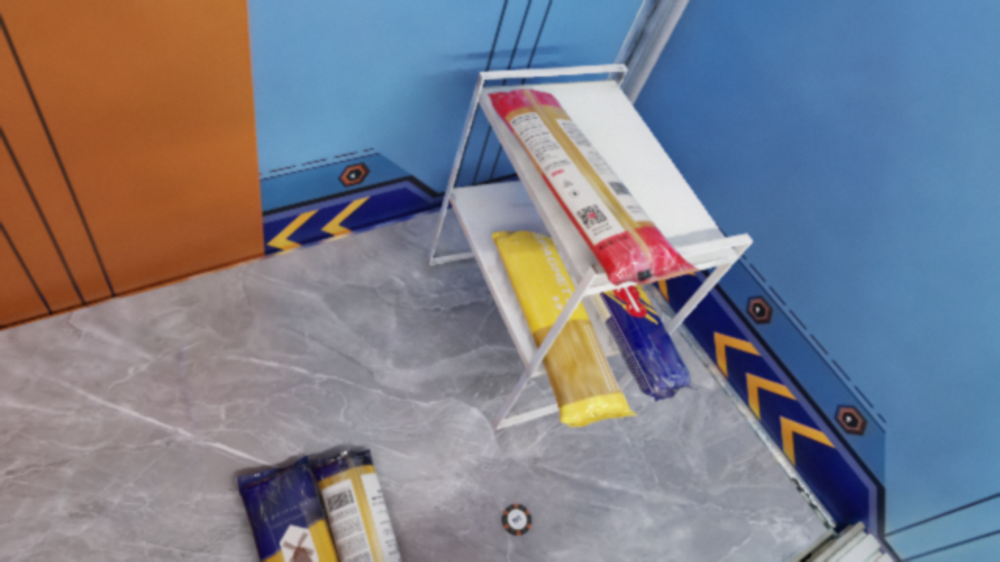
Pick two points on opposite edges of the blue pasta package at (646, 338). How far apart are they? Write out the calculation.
Physical size ≈ 6.5 cm
Edges: (620, 353), (665, 328)
Size in the image = √((665 − 620)² + (353 − 328)²) = 51 px
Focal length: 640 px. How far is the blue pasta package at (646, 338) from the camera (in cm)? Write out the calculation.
Distance from the camera = focal length × physical size ÷ size in the image = 640 × 6.5 ÷ 51 = 81.6 cm
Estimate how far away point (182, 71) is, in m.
0.655
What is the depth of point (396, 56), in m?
0.788
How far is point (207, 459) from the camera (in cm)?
75.4
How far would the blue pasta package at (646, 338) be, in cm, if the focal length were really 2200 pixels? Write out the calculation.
Distance from the camera = focal length × physical size ÷ size in the image = 2200 × 6.5 ÷ 51 = 280.4 cm
